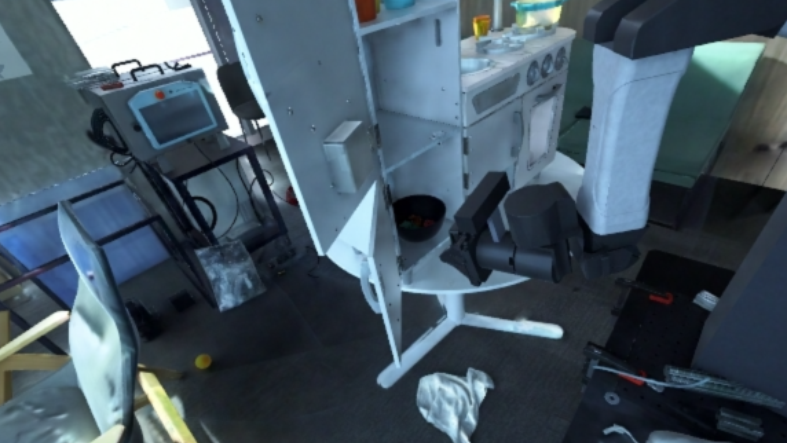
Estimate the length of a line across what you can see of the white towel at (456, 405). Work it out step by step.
Actual size: about 26.0 cm
Opposite edges: (417, 392), (478, 413)
Size in pixels = sqrt((478 - 417)^2 + (413 - 392)^2) = 65 px
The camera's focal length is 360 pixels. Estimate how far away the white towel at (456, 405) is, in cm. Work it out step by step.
Depth = focal length * actual size / size in pixels = 360 * 26.0 / 65 = 144.0 cm
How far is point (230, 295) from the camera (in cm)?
199.0
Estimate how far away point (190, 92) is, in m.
1.713
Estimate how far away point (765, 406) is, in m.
0.570
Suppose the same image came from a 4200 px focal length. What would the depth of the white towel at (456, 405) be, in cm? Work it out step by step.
Depth = focal length * actual size / size in pixels = 4200 * 26.0 / 65 = 1680.0 cm
